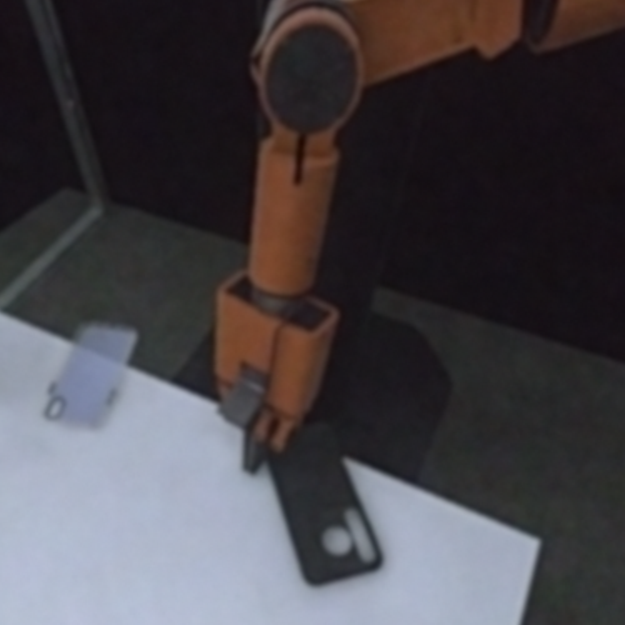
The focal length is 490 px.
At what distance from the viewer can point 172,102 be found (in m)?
1.59

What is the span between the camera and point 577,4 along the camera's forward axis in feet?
0.96

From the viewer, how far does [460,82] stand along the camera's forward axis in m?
1.29

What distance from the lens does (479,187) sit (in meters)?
1.41

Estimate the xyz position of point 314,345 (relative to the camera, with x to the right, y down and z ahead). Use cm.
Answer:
(-0.3, 3.0, 34.9)

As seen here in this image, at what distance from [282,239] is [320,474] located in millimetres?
264

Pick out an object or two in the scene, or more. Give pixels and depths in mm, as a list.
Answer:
- translucent lavender phone case [102, 347]: 586 mm
- black phone case [319, 479]: 476 mm

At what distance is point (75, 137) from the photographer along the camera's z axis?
5.509 feet

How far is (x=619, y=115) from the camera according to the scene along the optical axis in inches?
48.14

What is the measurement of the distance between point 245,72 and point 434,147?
51.4 centimetres

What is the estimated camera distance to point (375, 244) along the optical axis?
60.1 cm

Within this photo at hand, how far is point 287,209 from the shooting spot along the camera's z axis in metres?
0.31

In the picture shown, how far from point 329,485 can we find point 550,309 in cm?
124.2

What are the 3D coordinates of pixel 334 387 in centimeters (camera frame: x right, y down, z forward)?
(2.4, 12.9, 76.6)
